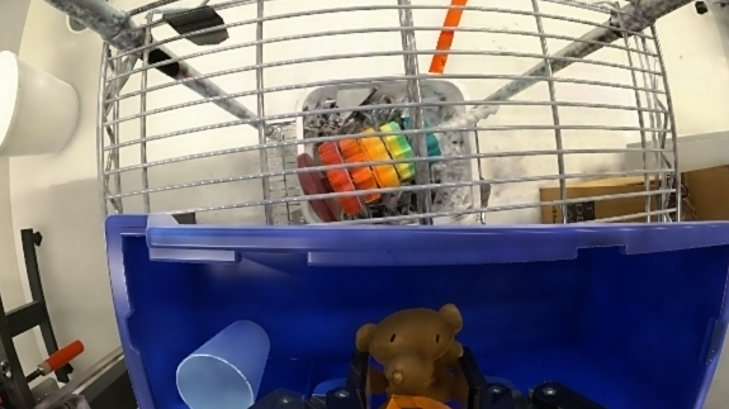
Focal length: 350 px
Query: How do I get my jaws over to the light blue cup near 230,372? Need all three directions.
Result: Left 0.123 m / down 0.046 m / forward 0.059 m
